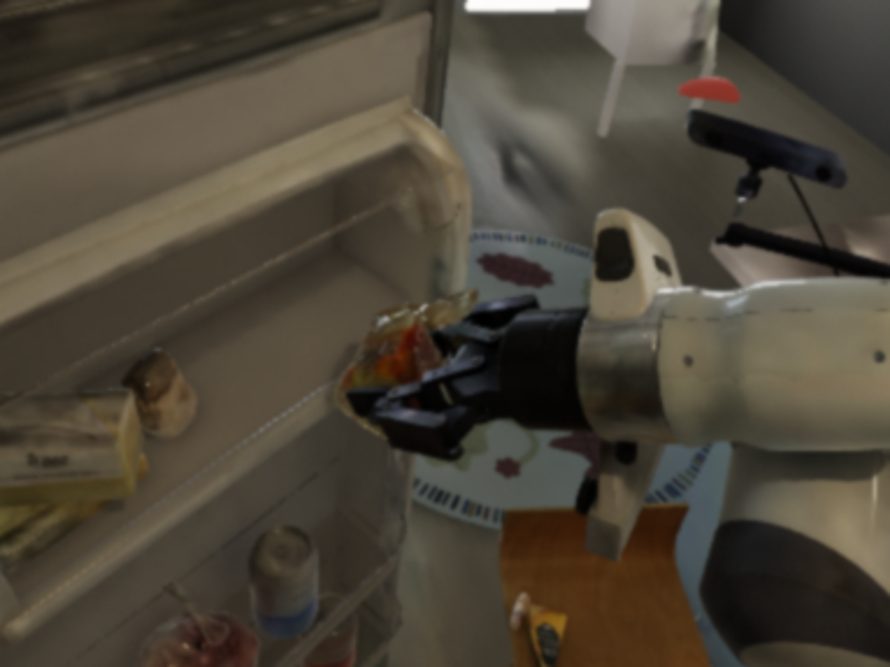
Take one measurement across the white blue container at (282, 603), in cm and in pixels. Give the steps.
Actual span ≈ 6.5 cm
Edges: (248, 582), (317, 582)
Apparent span = 317 - 248 = 69 px
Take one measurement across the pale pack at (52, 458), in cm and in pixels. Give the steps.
Actual span ≈ 6.2 cm
Edges: (48, 393), (56, 503)
Apparent span = √((56 - 48)² + (503 - 393)²) = 110 px
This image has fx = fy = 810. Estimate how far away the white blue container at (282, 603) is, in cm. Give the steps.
Distance from the camera = focal length · actual span / apparent span = 810 · 6.5 / 69 = 76.3 cm
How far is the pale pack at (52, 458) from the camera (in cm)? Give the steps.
Distance from the camera = focal length · actual span / apparent span = 810 · 6.2 / 110 = 45.7 cm
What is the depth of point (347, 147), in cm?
54.7
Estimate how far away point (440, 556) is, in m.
2.175
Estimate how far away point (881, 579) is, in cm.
39.5
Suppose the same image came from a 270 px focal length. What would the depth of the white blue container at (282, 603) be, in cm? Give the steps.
Distance from the camera = focal length · actual span / apparent span = 270 · 6.5 / 69 = 25.4 cm
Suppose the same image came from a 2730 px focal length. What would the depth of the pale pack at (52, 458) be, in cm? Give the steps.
Distance from the camera = focal length · actual span / apparent span = 2730 · 6.2 / 110 = 153.9 cm
